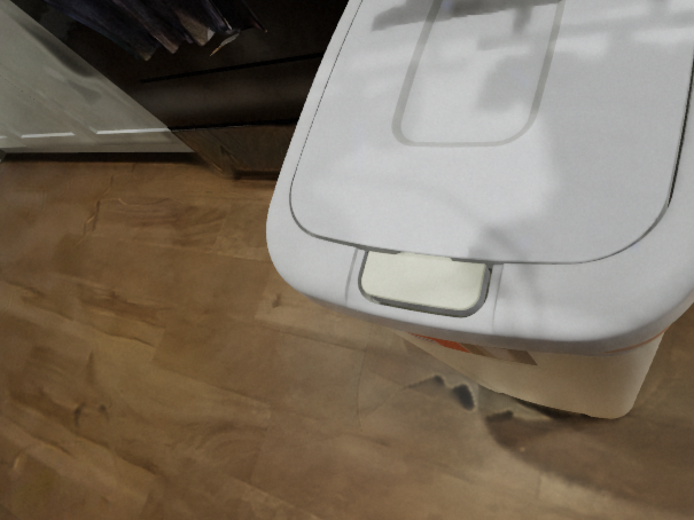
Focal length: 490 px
Can you estimate how far point x=172, y=65 is from point x=391, y=273, in inches? Digits only. 30.9
How far into the scene is point x=351, y=401, counting from the camera, in inches? Digits only. 36.6
Distance of point x=391, y=273 from the lens, in inches? Digits only. 12.7
Can you tell me which is farther away, point x=480, y=79 or point x=447, y=509? point x=447, y=509
Okay, point x=172, y=65 versus point x=585, y=499: which one's closer to the camera? point x=585, y=499
How far into the scene is point x=390, y=308, counting from the camera, in inches? Digits only. 12.8
Roughly how far is point x=480, y=79 from point x=585, y=499 in the actual scene, in inches? Digits only. 25.2
